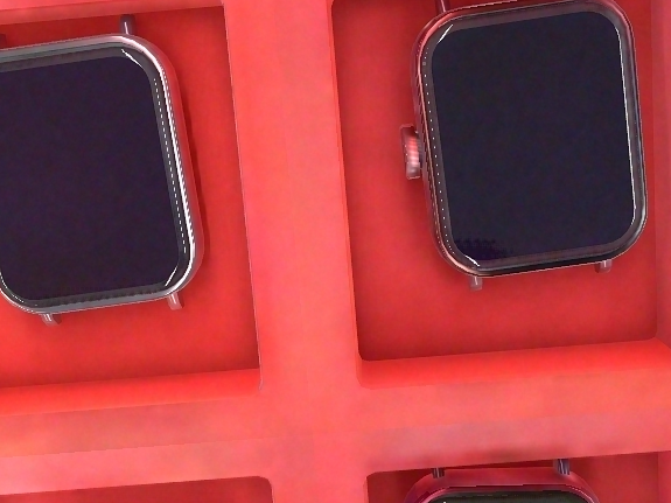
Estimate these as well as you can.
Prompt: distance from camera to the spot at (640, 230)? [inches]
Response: Around 5.6 in.

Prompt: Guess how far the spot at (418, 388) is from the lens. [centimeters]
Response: Around 14.3 cm.

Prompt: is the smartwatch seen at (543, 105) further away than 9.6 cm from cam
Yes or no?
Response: Yes.

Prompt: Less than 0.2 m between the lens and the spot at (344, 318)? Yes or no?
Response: Yes.

